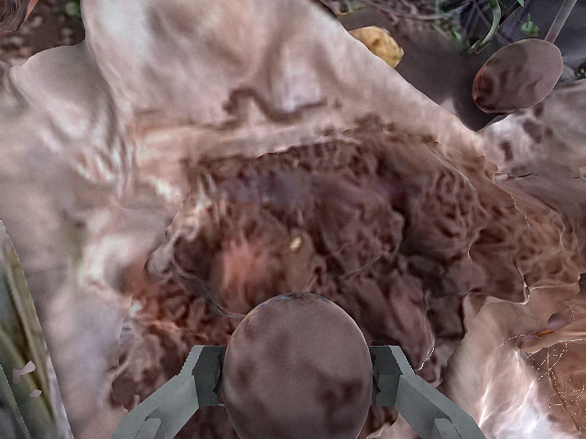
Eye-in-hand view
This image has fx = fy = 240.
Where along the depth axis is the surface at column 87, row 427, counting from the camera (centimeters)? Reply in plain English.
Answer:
The distance between the lens and the surface at column 87, row 427 is 16.7 cm.
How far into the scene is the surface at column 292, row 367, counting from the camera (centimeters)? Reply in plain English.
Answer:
From the lens, the surface at column 292, row 367 is about 8.6 cm away.
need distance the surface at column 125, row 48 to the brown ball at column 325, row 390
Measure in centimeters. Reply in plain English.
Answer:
The surface at column 125, row 48 and the brown ball at column 325, row 390 are 21.2 cm apart.
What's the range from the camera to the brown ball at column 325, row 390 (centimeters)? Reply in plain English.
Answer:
The depth of the brown ball at column 325, row 390 is 8.5 cm.
